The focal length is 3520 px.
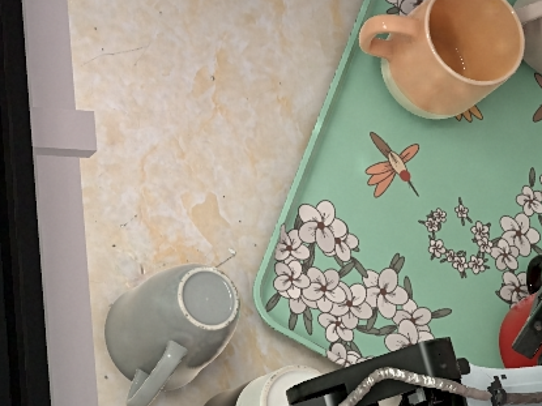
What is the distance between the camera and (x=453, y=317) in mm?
2798

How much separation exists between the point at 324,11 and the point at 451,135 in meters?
0.144

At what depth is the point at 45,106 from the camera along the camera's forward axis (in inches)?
65.91

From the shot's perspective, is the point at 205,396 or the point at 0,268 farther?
the point at 205,396

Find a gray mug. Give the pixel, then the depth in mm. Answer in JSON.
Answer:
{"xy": [139, 333], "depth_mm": 2619}

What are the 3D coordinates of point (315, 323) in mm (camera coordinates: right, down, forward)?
(35, 94, 2744)

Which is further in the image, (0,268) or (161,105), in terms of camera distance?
(161,105)

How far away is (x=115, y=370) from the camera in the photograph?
2.662 meters

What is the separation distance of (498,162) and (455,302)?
5.23 inches

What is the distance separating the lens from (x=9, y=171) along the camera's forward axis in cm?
162.9

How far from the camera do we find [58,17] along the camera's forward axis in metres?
1.693

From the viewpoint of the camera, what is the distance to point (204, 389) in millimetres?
2688

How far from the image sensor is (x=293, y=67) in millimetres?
2815

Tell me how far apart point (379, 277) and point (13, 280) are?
1187 mm

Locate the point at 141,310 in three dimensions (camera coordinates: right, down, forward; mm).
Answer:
(-96, 80, 2614)

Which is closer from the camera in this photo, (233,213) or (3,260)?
(3,260)

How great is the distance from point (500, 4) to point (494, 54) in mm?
49

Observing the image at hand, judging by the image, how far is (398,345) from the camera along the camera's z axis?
109.01 inches
